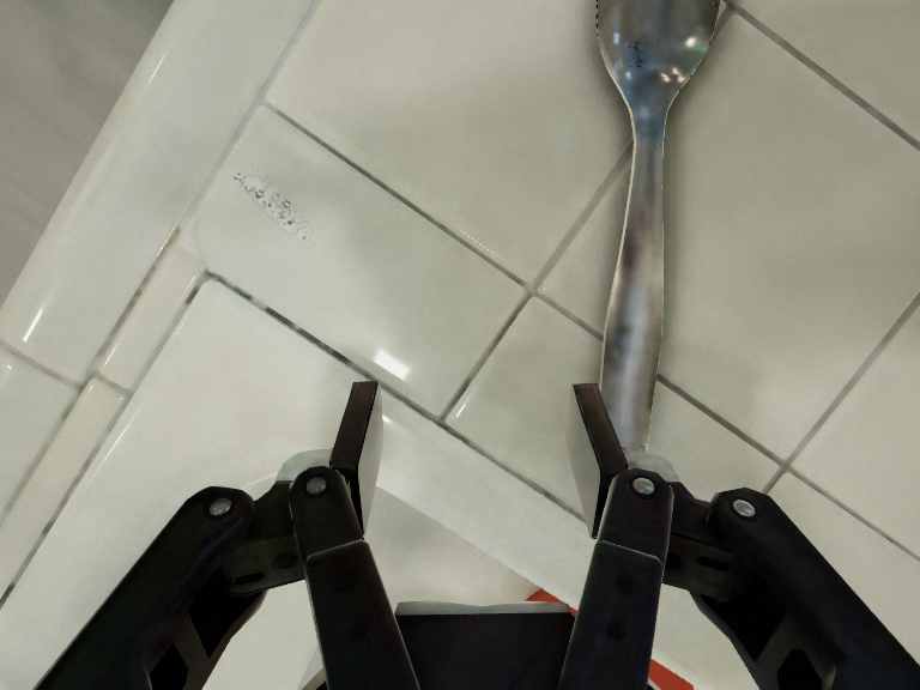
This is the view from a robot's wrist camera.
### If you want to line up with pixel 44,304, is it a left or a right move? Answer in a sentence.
With respect to the fingers, pixel 44,304 is located on the left.

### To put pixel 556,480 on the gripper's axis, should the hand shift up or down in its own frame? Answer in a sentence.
For pointing at pixel 556,480, the required vertical shift in the gripper's frame is down.

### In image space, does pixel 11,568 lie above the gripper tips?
No.

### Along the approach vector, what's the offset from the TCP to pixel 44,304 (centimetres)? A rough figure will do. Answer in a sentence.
To be level with pixel 44,304, the gripper must still advance 4 cm.

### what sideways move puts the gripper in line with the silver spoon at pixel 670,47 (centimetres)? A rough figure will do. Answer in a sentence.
Relative to the jaws, the side-to-side position of the silver spoon is 6 cm to the right.

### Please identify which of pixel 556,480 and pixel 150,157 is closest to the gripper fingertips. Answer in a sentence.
Given pixel 556,480 and pixel 150,157, the closer one to the gripper is pixel 556,480.

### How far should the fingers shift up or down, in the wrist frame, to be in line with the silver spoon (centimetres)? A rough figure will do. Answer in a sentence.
In the gripper frame, the silver spoon's up/down displacement from the approach line is 9 cm up.

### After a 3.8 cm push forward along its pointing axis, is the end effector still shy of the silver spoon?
yes

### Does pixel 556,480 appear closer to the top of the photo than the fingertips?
No.

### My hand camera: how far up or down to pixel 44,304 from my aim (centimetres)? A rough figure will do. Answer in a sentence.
For the arm to point straight at pixel 44,304, its up/down shift in the gripper's own frame is 1 cm up.

